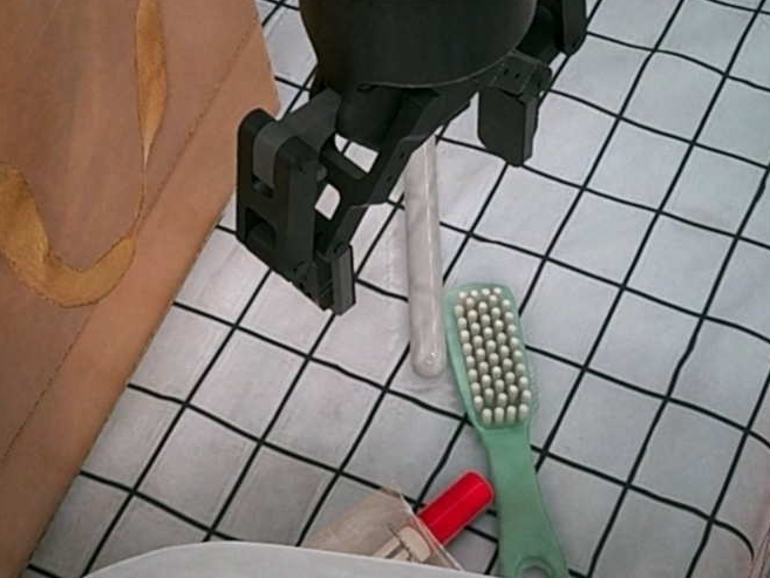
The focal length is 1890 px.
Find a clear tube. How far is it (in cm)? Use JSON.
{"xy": [427, 236], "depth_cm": 87.2}
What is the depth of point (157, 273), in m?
0.85
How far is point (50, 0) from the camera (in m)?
0.65
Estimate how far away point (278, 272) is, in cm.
61.3
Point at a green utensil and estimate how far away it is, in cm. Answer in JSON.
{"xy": [493, 319], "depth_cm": 84.5}
